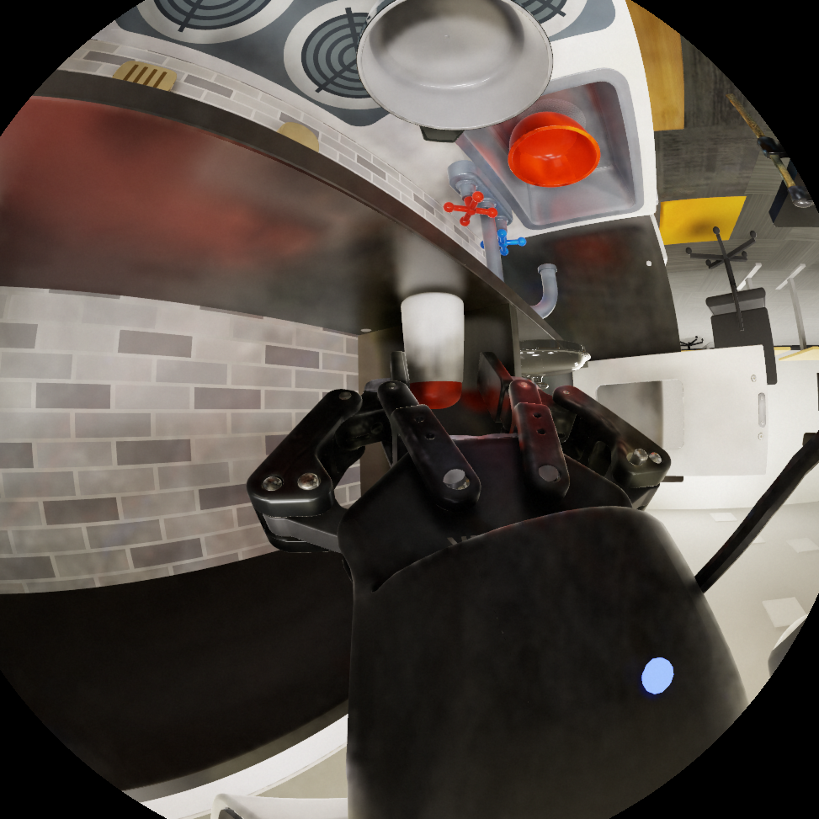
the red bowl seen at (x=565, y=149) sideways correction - Right by 203 mm.
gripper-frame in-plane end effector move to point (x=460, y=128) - Right by 26 mm; up by 156 mm.
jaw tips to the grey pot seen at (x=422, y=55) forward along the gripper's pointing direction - 100 mm.
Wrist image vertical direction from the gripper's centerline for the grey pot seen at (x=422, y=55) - Up.
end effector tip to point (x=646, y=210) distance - 428 mm.
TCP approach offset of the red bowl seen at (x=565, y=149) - 254 mm.
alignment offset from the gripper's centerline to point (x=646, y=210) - Right by 330 mm; up by 150 mm.
